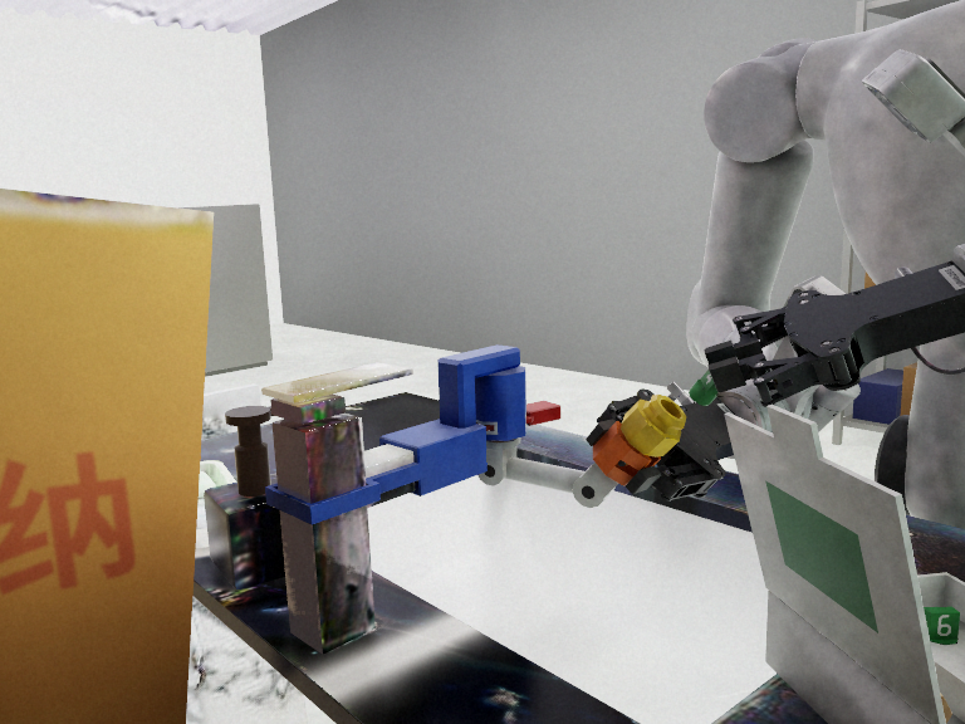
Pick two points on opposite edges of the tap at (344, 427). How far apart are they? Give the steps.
Real span ≈ 8.0 cm
Opposite edges: (332, 372), (358, 487)
Apparent span = √((358 - 332)² + (487 - 372)²) = 118 px
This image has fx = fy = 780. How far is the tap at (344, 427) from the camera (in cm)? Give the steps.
Distance from the camera = focal length · real span / apparent span = 780 · 8.0 / 118 = 52.9 cm
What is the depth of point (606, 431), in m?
0.570
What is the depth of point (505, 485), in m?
0.902
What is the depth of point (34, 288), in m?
0.454
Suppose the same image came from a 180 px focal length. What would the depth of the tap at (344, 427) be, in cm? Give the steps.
Distance from the camera = focal length · real span / apparent span = 180 · 8.0 / 118 = 12.2 cm
